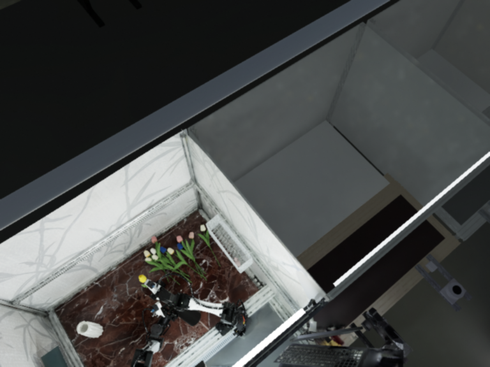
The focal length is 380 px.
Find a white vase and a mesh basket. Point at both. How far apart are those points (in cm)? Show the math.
White vase: at (88, 330), depth ≈ 215.9 cm
Mesh basket: at (245, 265), depth ≈ 225.0 cm
Difference across the image ≈ 94.6 cm
Depth difference = 225.0 − 215.9 = 9.1 cm
Distance = √(difference across the image² + depth difference²) = √(94.6² + 9.1²) = 95.0 cm
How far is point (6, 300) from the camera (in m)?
2.03
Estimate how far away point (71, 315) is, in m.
2.42
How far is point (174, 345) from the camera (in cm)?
235.1
